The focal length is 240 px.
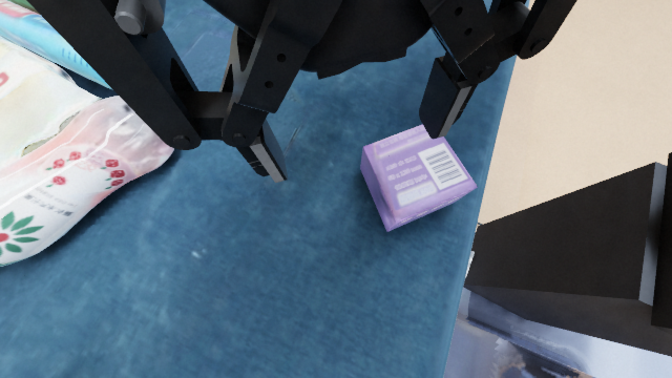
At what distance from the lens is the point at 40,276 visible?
0.215m

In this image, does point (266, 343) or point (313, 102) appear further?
point (313, 102)

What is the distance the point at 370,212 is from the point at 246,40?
0.171 meters

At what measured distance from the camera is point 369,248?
0.212 meters

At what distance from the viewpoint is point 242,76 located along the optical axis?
0.071 metres

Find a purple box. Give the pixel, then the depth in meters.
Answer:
(404,192), 0.182 meters

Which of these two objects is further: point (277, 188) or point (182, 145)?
point (277, 188)

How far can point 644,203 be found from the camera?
22.3cm

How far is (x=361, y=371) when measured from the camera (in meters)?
0.181

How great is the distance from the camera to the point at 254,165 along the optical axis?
0.117m

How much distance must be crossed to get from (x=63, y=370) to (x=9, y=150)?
0.195 m

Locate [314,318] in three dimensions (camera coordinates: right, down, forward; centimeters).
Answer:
(-1.8, 10.7, 19.5)

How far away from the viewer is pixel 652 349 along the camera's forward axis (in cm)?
27.2

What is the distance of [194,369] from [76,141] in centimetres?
20.4

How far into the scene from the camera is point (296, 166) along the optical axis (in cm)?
24.2

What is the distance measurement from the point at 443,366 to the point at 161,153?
30.2cm

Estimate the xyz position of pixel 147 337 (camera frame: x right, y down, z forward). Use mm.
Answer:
(-155, 122, 195)

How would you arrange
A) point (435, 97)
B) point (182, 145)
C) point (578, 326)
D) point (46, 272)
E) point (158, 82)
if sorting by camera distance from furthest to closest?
point (578, 326) > point (46, 272) > point (435, 97) > point (182, 145) > point (158, 82)
